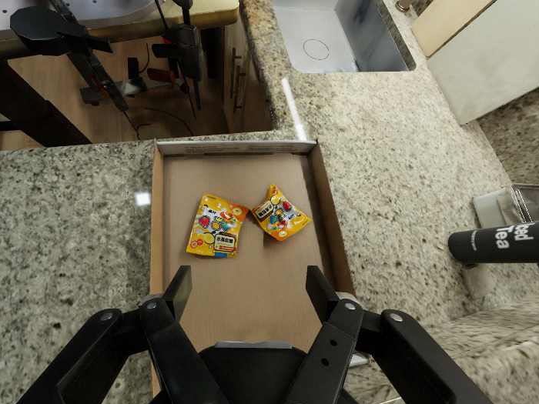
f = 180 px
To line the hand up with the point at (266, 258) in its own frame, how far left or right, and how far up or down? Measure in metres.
The alignment correction needed for the point at (266, 258) in the end effector's frame is 0.036m to the right and 0.087m down.
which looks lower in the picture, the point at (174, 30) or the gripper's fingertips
In the picture, the gripper's fingertips appear lower than the point at (174, 30).
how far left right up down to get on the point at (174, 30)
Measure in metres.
Lining up the fingers on the point at (174, 30) means moving them 0.131m to the left and 0.311m up.
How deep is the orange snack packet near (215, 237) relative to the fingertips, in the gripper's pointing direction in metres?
The axial distance from the jaws to the orange snack packet near (215, 237) is 0.160m.
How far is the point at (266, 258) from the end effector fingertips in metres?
Measured from the fingertips, the point at (266, 258) is 0.192m away.
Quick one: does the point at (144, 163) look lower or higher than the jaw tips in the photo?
The point at (144, 163) is higher in the photo.
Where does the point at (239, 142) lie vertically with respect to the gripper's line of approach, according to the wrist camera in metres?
According to the wrist camera, the point at (239, 142) sits relative to the claw's center line at 0.121m up.
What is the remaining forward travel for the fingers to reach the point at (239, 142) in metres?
Along the tool axis, the point at (239, 142) sits beyond the tool tip by 0.249m.
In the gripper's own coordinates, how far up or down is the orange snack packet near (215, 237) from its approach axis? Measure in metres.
In the gripper's frame, the vertical correction needed to align with the orange snack packet near (215, 237) is 0.042m down.
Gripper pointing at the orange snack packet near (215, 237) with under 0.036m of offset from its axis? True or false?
False.
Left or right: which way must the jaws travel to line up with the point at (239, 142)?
For alignment with the point at (239, 142), the direction of travel is left.
